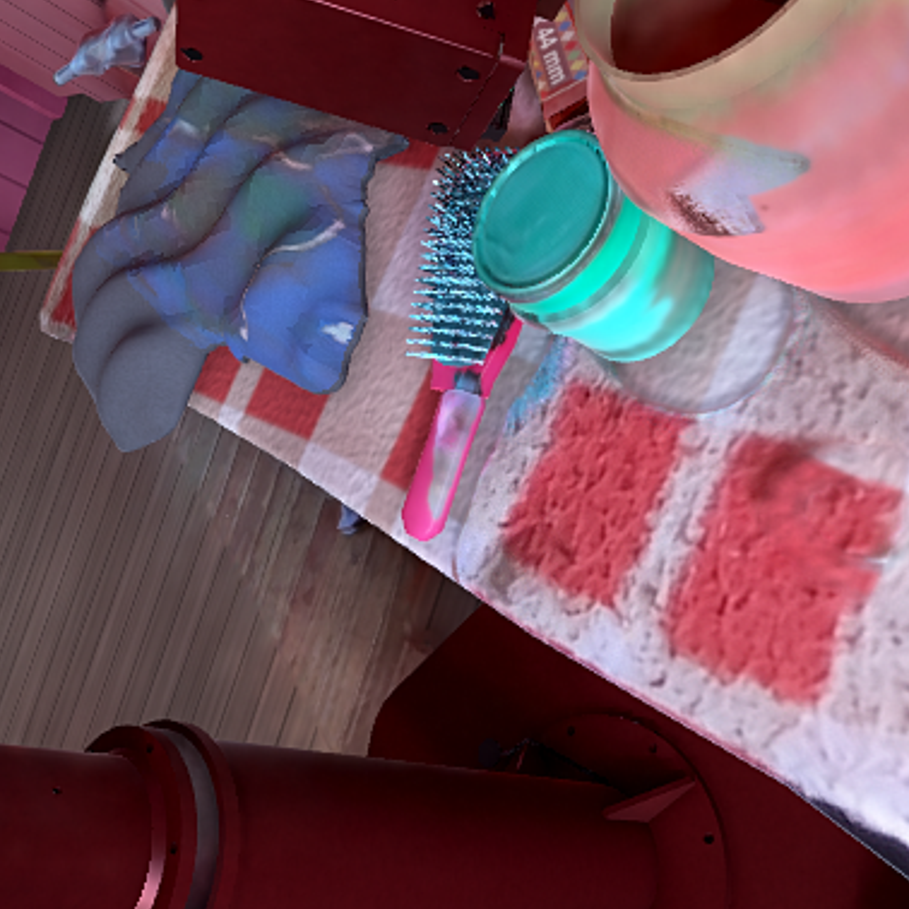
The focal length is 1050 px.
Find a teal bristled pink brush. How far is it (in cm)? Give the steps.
Position in the image: (458, 335)
Edges: (446, 521), (483, 151)
Size in pixels = √((483 - 446)² + (521 - 151)²) = 372 px
Physical size ≈ 15.7 cm
Distance = focal length × physical size / size in pixels = 1050 × 15.7 / 372 = 44.3 cm
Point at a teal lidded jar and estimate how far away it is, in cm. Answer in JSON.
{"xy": [645, 275], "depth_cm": 35.3}
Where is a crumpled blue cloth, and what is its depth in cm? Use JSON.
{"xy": [193, 270], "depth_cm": 59.2}
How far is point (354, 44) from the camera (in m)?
0.224
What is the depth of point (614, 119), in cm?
29.1
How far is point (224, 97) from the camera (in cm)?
63.5
